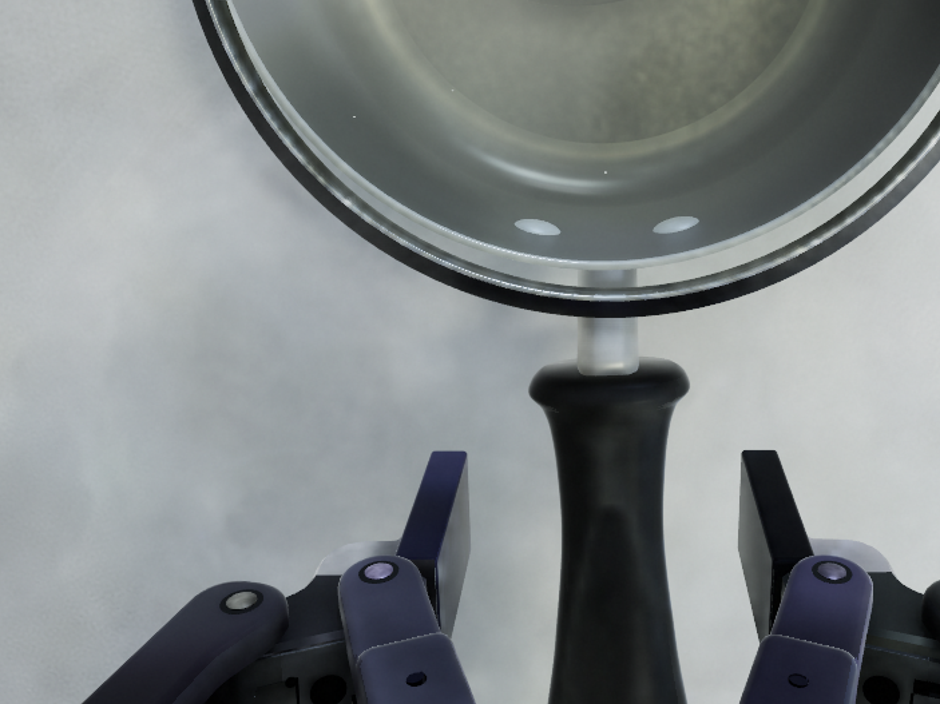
Query: How far in front of the tool tip does the black pot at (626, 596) sit along the gripper's axis, ignoring sideways offset?
Result: 0.7 cm along the approach axis.
Query: need to line the fingers up with pixel (80, 229), which way, left or right?
Result: I'm going with left.
Query: Pixel (80, 229) is how far from the camera?
Result: Somewhere near 28.8 cm.
Query: Which side of the fingers is the black pot on, and how far over?
Result: Roughly 0.5 cm to the right for the black pot.
Query: What is the up/down distance the TCP must travel in the tool frame to align with the black pot?
Result: It's 2.8 cm down.
Query: In the wrist camera's image, what's the vertical gap between pixel (80, 229) and the gripper's pointing direction?
Result: Should be 2.9 cm up.
